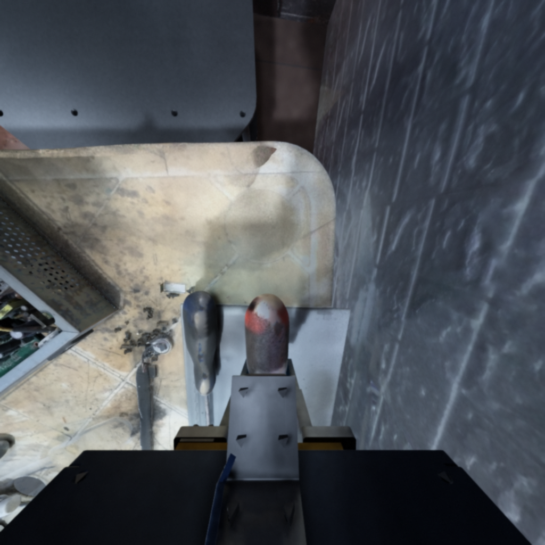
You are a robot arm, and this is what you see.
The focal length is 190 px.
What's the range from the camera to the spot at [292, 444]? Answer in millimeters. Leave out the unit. 72
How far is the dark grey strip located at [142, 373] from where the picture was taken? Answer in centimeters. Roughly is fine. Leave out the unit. 20
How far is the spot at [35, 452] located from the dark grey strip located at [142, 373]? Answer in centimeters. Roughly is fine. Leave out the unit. 20
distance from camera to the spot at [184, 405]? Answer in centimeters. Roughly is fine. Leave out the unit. 23
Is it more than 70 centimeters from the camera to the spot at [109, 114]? no
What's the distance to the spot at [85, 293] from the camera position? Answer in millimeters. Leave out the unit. 173
